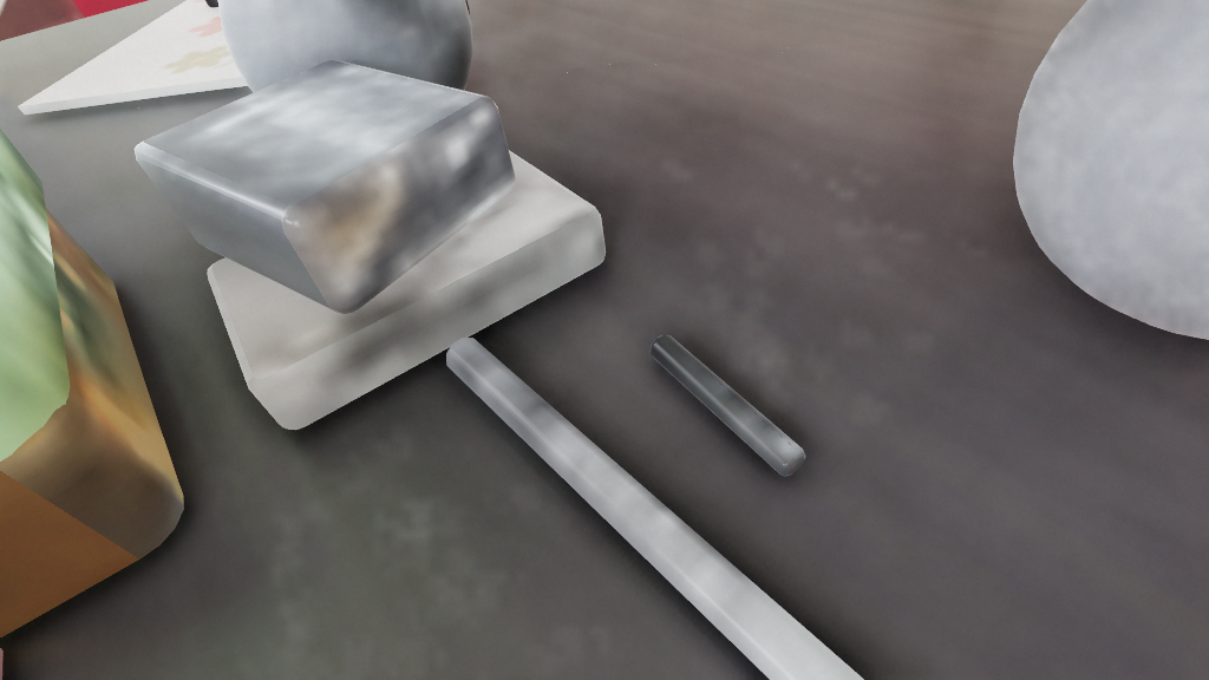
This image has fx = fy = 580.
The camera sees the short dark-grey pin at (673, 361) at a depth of 9.0 cm.
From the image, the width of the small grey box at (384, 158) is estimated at 5.8 cm.
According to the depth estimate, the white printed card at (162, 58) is 23.0 cm from the camera.
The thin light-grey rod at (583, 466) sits 7.6 cm from the camera.
